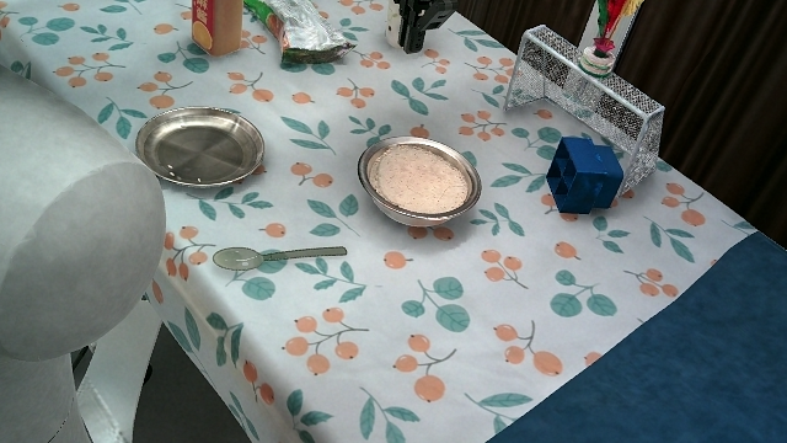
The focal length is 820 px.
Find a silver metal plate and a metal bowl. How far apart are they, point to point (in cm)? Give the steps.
Silver metal plate: pixel (221, 150), depth ~ 91.8 cm
Metal bowl: pixel (450, 154), depth ~ 92.8 cm
Gap in the image plane ~ 25.5 cm
Depth gap = 92.8 - 91.8 = 1.0 cm
Straight-line distance = sqrt(gap in the image plane**2 + depth gap**2) = sqrt(25.5**2 + 1.0**2) = 25.5 cm
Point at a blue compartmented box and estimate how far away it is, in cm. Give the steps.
Location: (588, 177)
Opposite edges: (570, 213), (597, 145)
Size in the image = sqrt((597 - 570)**2 + (213 - 145)**2) = 73 px
Physical size ~ 8.4 cm
Distance = focal length * physical size / size in the image = 820 * 8.4 / 73 = 94.4 cm
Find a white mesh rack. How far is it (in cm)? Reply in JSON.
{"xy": [647, 124], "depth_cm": 90.7}
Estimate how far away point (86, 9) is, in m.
1.077
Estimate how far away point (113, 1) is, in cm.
110.1
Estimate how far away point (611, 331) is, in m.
0.823
